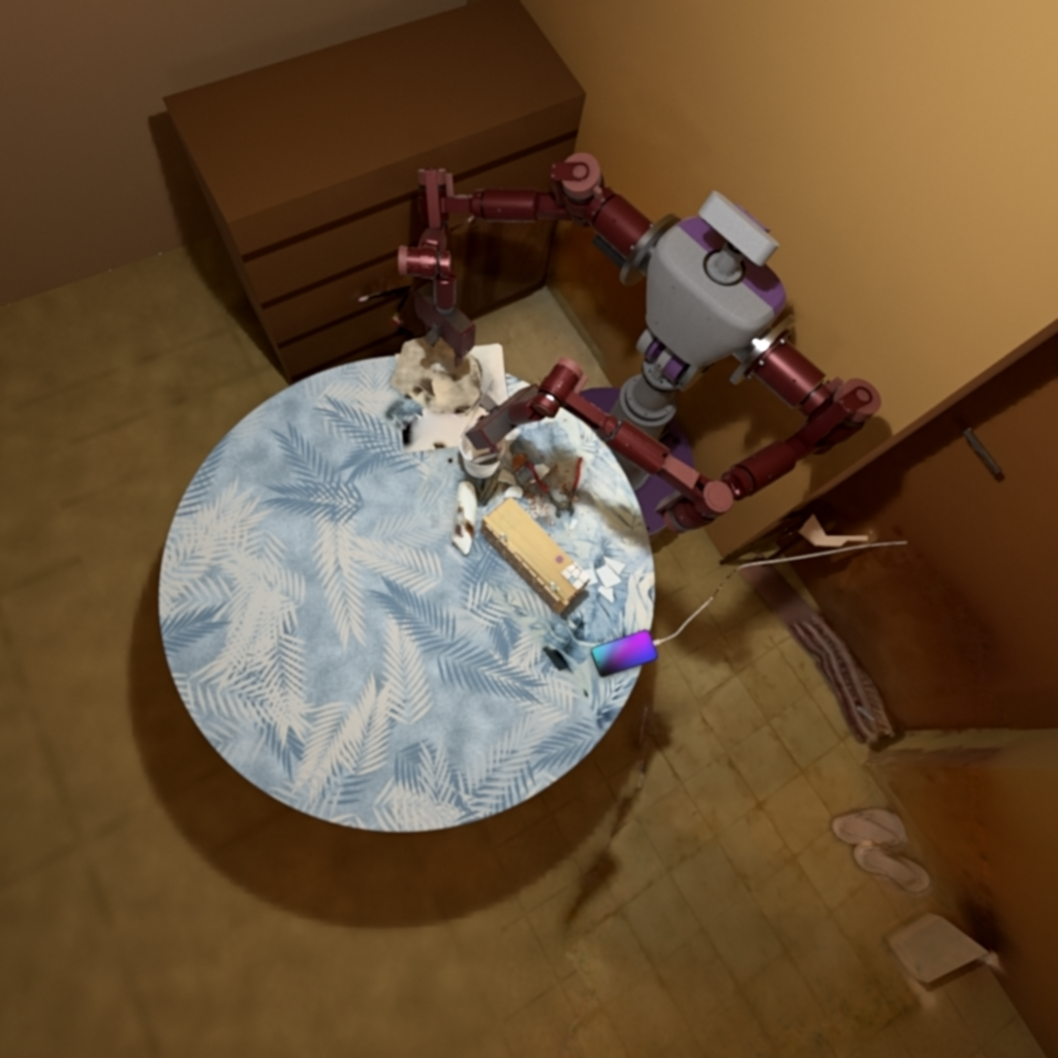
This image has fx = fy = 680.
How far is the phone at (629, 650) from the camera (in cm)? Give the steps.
Physical size ≈ 15.6 cm
Edges: (594, 663), (653, 643)
Size in pixels = √((653 - 594)² + (663 - 643)²) = 62 px
Depth = focal length · physical size / size in pixels = 680 · 15.6 / 62 = 171.1 cm
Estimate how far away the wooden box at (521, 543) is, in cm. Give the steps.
Physical size ≈ 27.9 cm
Edges: (490, 512), (574, 597)
Size in pixels = √((574 - 490)² + (597 - 512)²) = 120 px
Depth = focal length · physical size / size in pixels = 680 · 27.9 / 120 = 158.1 cm
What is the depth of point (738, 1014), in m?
2.09
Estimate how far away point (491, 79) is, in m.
1.99
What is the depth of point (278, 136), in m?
1.84
